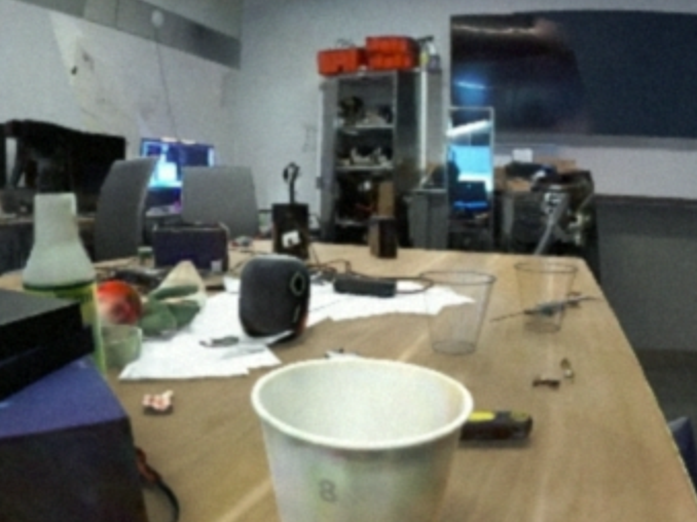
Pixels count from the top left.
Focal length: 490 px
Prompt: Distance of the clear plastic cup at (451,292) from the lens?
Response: about 55.0 cm

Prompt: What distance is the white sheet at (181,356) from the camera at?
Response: about 53.7 cm

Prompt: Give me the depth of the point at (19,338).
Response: about 22.7 cm

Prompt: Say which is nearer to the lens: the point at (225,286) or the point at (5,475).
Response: the point at (5,475)

